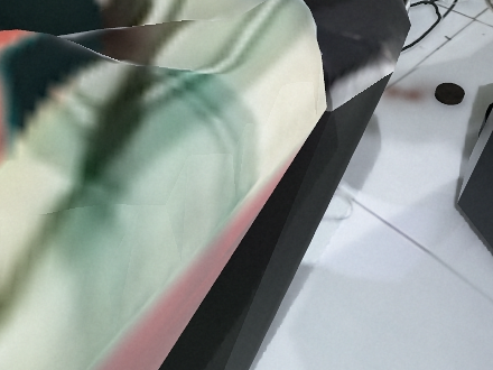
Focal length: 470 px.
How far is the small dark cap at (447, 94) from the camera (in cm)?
72.9
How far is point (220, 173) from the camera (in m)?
0.119
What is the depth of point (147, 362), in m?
0.175
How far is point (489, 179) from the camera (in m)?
0.523
